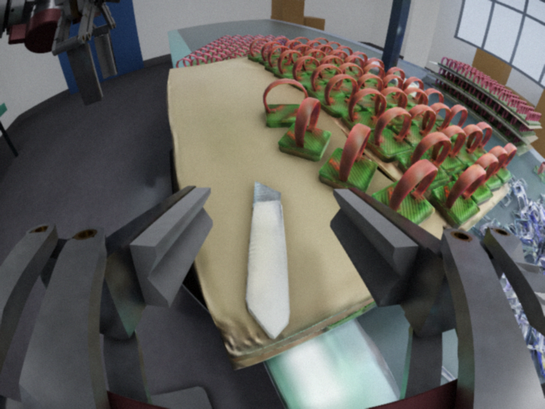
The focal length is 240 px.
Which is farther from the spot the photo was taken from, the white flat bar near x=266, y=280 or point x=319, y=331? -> That's point x=319, y=331.
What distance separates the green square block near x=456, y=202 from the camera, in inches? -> The camera is 7in from the green square block near x=456, y=202.
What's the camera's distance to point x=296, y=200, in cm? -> 18cm from the camera.
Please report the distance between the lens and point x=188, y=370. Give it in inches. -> It's roughly 29in from the lens.
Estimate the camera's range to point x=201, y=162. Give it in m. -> Point x=201, y=162 sits about 0.21m away.
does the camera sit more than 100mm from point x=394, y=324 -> yes
